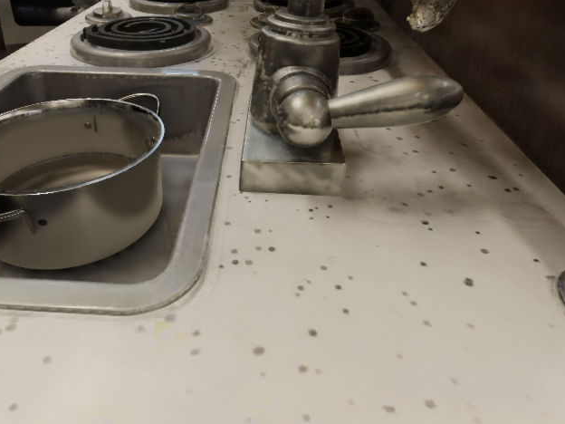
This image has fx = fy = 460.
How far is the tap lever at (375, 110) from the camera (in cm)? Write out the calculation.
Physical span ≈ 7.6 cm
Endpoints: (272, 110), (450, 110)
Span in the image = 450 − 272 = 178 px
Distance = focal length × physical span / span in the image = 460 × 7.6 / 178 = 19.6 cm
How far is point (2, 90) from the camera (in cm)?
33.5
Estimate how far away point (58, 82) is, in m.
0.37
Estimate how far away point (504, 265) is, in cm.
18.2
